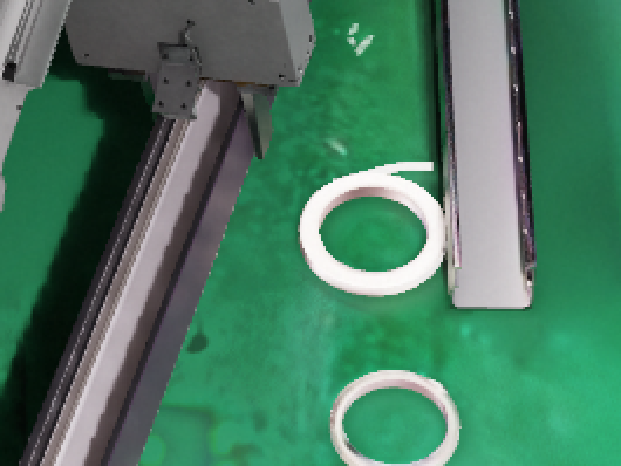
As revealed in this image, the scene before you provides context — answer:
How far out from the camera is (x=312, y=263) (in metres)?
2.518

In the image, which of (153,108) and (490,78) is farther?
(490,78)

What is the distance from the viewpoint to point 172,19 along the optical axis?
2.359 metres

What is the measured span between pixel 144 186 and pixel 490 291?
0.261 meters

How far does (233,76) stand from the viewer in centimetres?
238.7

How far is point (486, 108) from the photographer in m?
2.619

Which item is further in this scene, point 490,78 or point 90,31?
point 490,78

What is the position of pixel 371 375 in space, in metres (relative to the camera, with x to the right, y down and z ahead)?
(0.041, 0.097, 2.456)

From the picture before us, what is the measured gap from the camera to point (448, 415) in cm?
243.7

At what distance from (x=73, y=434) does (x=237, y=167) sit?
225 millimetres

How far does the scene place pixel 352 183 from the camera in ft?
8.407

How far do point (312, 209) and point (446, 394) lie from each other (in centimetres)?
18.3

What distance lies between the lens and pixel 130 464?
229.4 centimetres

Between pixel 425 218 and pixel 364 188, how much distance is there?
5.0cm

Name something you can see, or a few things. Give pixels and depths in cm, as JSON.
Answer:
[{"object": "long dark channel", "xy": [99, 392], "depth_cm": 235.2}, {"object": "white tape roll", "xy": [420, 202], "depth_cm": 255.3}, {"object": "thin tape roll", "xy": [430, 462], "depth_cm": 241.2}]

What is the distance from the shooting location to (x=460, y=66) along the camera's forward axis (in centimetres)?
264.5

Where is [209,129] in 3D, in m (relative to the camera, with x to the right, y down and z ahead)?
(-0.069, -0.070, 2.486)
